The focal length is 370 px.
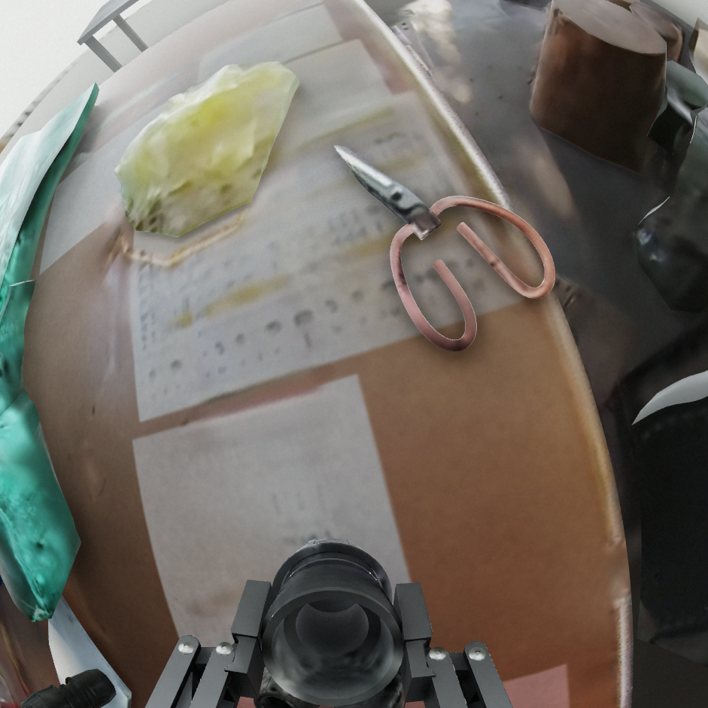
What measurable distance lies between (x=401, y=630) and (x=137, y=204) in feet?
1.299

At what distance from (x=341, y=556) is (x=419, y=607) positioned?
48 millimetres

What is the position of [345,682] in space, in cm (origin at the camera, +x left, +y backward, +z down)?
(0.2, -7.4, 9.1)

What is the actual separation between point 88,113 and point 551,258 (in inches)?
26.38

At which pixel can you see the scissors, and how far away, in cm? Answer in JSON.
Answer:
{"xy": [417, 221], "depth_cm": 23.1}

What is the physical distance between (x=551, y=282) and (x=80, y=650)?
22.19 inches

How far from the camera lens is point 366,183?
246 mm

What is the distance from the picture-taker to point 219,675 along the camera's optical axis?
0.060 metres

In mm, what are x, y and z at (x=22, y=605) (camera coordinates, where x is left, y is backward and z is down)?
(271, -163, 208)

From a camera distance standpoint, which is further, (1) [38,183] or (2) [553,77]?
(2) [553,77]

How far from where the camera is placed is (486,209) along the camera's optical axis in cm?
22.3

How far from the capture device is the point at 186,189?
0.965 ft

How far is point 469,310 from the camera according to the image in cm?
21.1

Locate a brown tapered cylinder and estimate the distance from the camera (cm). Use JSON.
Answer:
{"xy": [621, 56], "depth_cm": 56.9}

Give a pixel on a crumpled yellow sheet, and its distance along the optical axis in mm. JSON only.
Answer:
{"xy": [218, 146], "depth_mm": 270}

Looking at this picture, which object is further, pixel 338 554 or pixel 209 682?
pixel 338 554

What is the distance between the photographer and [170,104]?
0.880 feet

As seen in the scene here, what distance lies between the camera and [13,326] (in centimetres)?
31.1

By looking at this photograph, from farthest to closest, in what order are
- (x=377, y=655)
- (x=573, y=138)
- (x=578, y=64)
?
(x=573, y=138) → (x=578, y=64) → (x=377, y=655)

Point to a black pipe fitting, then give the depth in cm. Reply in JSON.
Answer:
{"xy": [350, 650], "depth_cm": 8.8}

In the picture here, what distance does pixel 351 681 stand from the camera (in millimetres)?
74
